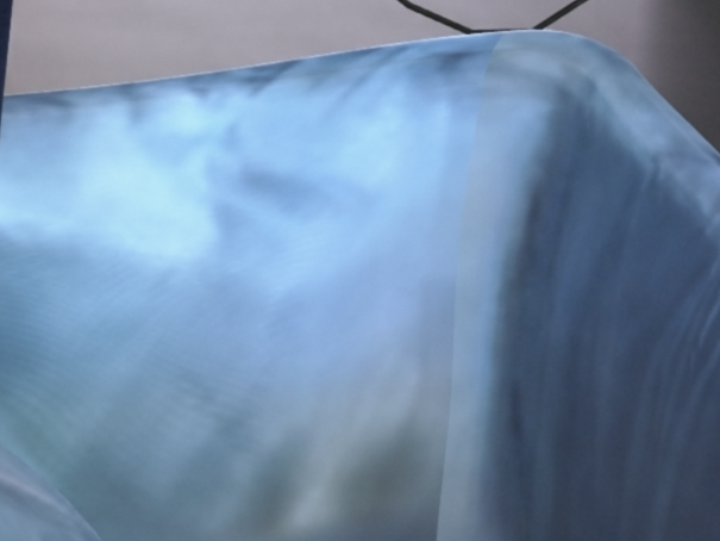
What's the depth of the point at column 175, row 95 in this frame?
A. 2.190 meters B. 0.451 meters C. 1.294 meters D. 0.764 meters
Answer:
D.
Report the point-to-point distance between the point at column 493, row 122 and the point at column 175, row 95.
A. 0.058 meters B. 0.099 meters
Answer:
B.
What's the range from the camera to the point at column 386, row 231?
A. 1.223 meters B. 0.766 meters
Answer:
B.
